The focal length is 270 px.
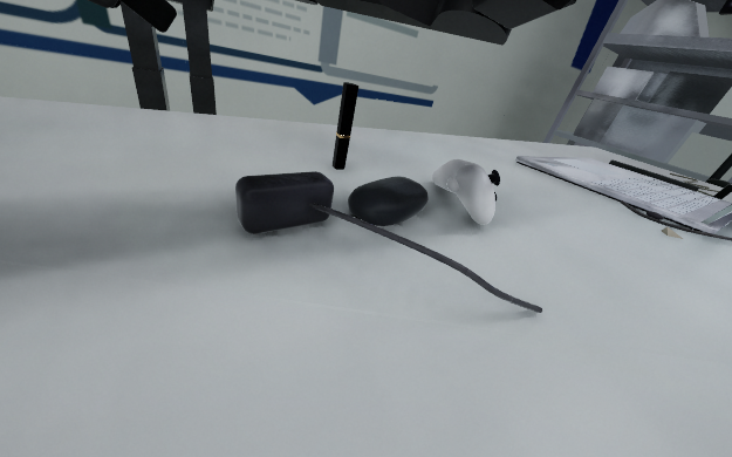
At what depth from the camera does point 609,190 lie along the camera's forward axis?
48.9cm

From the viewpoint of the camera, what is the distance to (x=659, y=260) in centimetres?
31.0

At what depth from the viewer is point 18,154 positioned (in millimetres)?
228

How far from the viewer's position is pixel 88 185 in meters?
0.211

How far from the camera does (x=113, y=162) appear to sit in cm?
24.9

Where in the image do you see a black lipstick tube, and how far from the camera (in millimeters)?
(347,106), 305 millimeters

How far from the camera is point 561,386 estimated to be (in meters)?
0.147

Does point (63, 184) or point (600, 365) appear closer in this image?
point (600, 365)

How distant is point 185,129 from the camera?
0.359 meters

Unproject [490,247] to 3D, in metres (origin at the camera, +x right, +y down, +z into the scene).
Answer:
(0.116, 0.018, 0.256)

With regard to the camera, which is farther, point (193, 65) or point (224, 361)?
point (193, 65)

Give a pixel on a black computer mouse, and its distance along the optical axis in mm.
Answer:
(389,200), 244 mm

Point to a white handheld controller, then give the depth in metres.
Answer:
(465, 179), 0.275 metres

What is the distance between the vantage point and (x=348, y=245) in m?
0.214

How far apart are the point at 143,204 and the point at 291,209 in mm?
114

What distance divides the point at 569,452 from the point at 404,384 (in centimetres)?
7.4

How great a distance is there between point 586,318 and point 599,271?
91mm

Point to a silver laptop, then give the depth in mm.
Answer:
(603, 179), 557 mm

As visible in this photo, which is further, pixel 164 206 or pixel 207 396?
pixel 164 206

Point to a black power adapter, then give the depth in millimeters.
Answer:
(291, 195), 194 millimeters

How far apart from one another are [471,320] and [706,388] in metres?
0.142

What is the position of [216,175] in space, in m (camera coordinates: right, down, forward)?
(-0.148, -0.053, 0.268)
